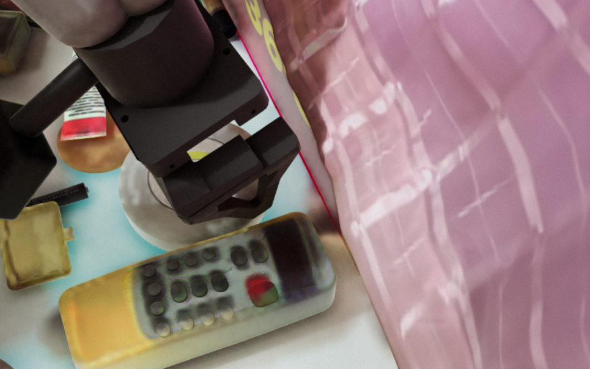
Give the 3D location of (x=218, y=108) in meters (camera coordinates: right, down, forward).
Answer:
(-0.035, -0.034, 0.321)

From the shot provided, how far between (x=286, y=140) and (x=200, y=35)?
0.207 feet

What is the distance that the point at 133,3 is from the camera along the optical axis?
287 millimetres

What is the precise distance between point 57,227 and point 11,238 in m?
0.026

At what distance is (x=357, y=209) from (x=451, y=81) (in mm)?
76

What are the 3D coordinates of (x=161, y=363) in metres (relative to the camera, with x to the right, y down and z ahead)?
(-0.070, 0.093, 0.374)

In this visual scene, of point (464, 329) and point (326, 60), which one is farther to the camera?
point (326, 60)

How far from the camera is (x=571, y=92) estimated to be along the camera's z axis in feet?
0.699

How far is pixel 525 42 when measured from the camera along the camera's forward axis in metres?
0.231

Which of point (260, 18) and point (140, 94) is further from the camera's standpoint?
point (260, 18)

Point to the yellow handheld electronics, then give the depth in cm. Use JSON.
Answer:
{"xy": [280, 279], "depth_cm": 37.9}

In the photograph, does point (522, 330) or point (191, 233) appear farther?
point (191, 233)

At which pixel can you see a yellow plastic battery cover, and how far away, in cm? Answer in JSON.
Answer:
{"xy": [37, 236], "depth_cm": 42.1}

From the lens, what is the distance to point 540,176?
0.226m

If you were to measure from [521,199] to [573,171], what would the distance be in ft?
0.083

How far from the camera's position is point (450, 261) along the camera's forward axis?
0.265 meters

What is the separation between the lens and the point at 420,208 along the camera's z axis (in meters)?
0.287

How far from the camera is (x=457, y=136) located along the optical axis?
0.904 ft

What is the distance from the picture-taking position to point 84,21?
0.281 metres
